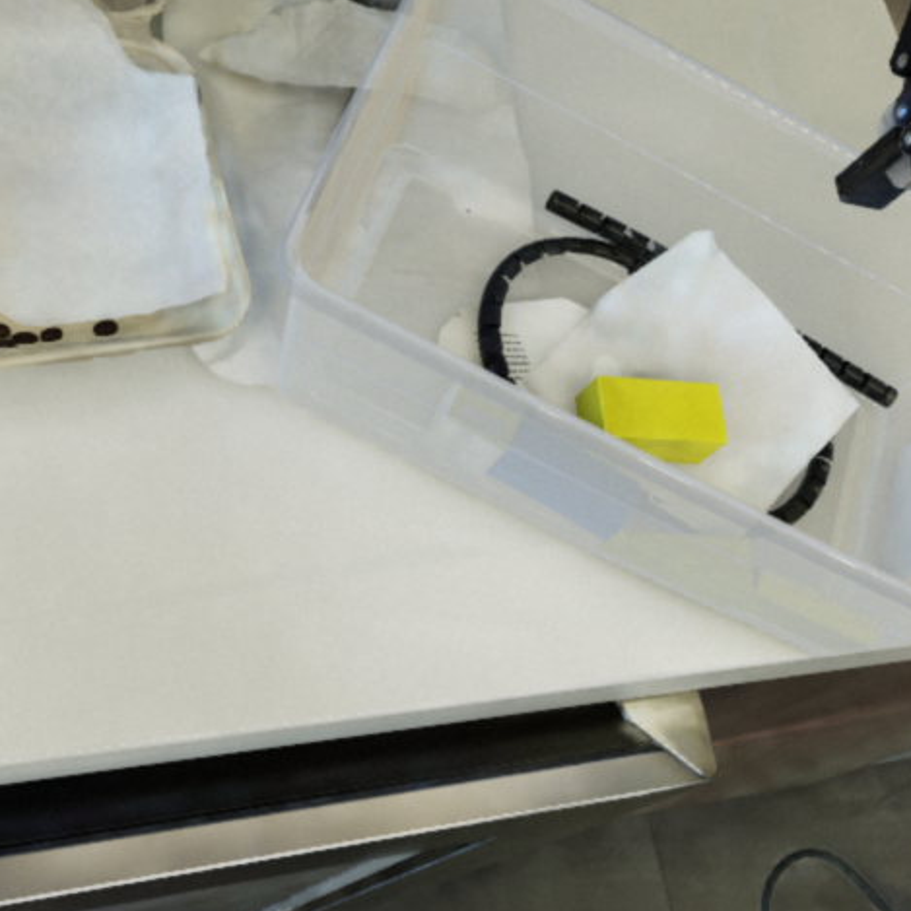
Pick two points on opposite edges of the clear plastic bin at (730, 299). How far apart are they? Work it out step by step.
Real size ≈ 21.0 cm
Endpoints: (602, 557), (816, 128)
Size in pixels = sqrt((816 - 602)^2 + (557 - 128)^2) = 479 px
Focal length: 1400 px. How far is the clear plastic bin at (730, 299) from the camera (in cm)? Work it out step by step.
Distance = focal length * real size / size in pixels = 1400 * 21.0 / 479 = 61.4 cm
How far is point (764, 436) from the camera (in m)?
0.67
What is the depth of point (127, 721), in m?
0.52
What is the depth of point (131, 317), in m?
0.58
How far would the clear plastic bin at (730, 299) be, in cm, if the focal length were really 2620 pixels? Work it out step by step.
Distance = focal length * real size / size in pixels = 2620 * 21.0 / 479 = 114.9 cm
